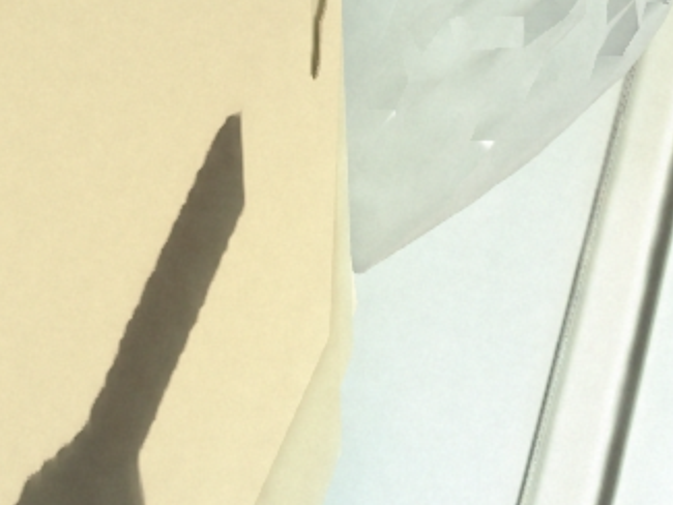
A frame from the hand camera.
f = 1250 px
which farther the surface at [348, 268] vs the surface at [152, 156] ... The surface at [348, 268]
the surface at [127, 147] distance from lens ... 5.9 inches
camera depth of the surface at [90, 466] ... 6.3 inches
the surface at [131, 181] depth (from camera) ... 6.0 inches
